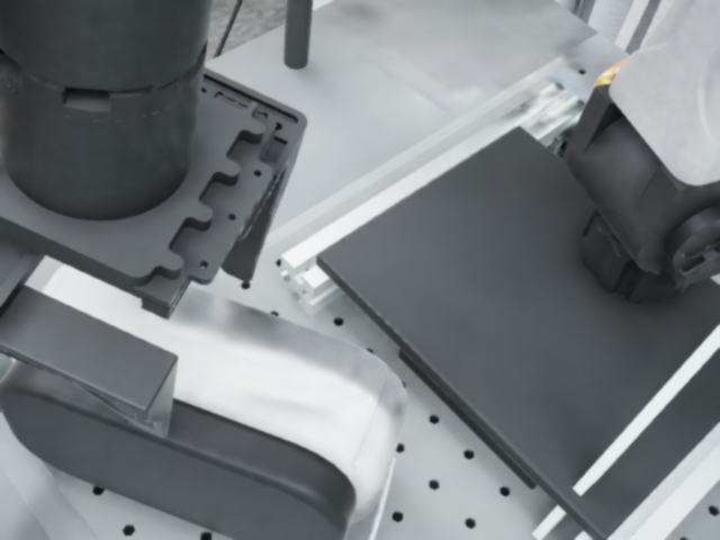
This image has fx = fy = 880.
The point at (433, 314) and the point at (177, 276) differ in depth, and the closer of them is the point at (177, 276).
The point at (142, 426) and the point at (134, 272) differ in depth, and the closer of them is the point at (134, 272).
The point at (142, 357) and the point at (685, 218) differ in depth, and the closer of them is the point at (142, 357).
